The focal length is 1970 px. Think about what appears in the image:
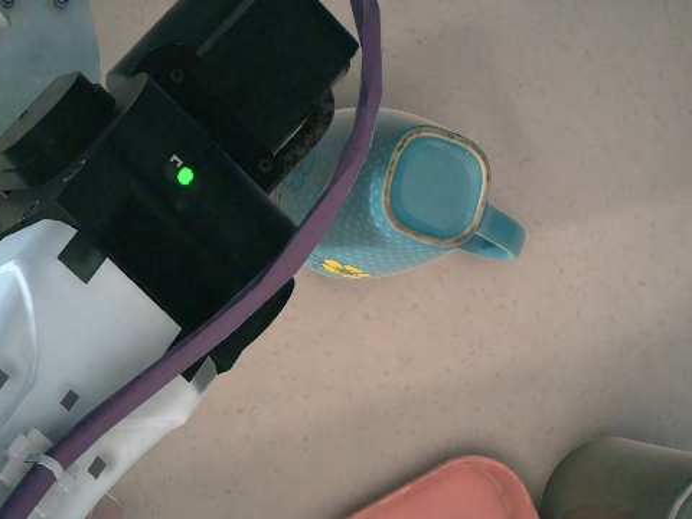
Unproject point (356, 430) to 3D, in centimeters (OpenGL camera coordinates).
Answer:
(0.5, -8.3, -95.6)

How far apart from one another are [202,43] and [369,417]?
376mm

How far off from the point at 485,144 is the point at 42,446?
53.1cm

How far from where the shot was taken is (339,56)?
61.2 cm

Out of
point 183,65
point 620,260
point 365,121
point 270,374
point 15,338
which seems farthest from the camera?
point 620,260

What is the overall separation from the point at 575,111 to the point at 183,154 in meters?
0.496

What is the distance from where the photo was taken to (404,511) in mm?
962

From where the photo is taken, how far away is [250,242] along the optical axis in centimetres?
53.9

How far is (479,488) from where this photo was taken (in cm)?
97.7

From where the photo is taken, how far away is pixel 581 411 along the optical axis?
3.291 feet

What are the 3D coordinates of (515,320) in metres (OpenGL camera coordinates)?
(0.085, -0.031, -0.988)

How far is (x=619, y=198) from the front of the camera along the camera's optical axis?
1.011 meters

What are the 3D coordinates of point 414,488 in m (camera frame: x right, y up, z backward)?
(0.034, -0.112, -0.964)

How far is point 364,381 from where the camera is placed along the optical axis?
3.140 feet

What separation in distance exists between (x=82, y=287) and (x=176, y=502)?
43.0cm

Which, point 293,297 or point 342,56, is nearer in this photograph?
point 342,56

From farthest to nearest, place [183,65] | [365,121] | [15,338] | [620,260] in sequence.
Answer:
[620,260] > [183,65] > [365,121] > [15,338]

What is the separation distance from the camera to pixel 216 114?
596 millimetres

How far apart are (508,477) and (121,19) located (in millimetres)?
293

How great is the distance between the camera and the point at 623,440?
0.993m

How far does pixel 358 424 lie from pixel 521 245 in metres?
0.120

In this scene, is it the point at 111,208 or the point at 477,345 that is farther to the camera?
the point at 477,345

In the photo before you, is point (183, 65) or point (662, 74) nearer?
point (183, 65)
